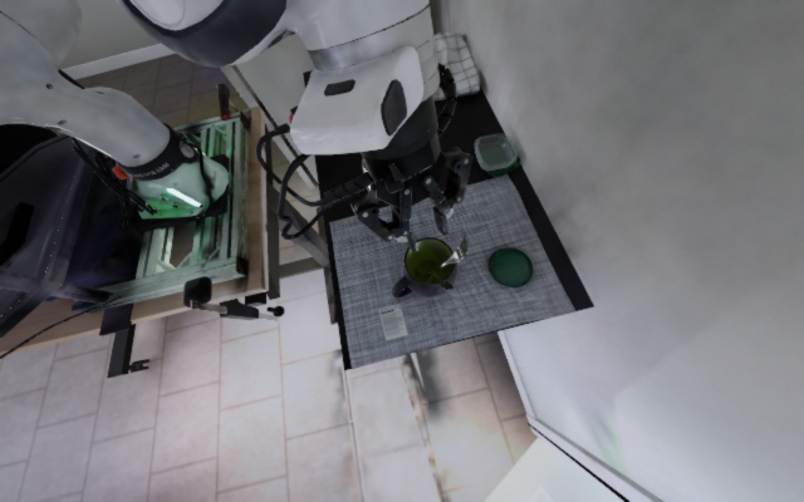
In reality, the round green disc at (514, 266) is 3.5 in wide.
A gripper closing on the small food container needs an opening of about 3.8 in.
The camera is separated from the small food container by 24.7 in.
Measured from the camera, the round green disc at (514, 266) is 20.8 in away.
